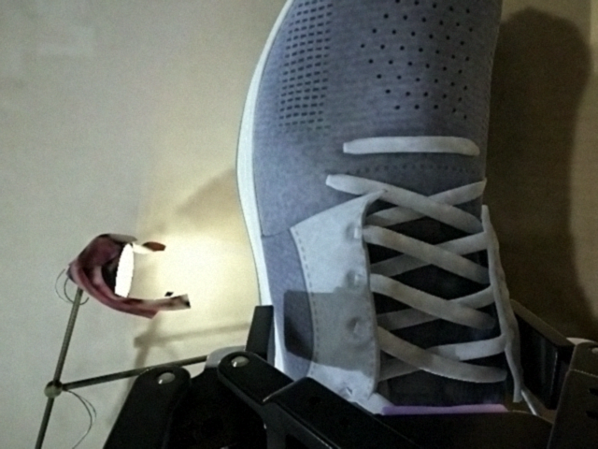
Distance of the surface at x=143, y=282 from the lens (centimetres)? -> That's 154.1cm.
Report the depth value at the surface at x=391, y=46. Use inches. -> Roughly 5.0in from the viewpoint.
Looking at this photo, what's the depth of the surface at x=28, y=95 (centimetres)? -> Roughly 130.1cm from the viewpoint.
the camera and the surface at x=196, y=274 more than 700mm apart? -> yes
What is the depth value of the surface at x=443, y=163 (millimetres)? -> Around 132mm.
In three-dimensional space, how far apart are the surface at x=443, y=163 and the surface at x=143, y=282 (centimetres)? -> It comes to 157.9cm.
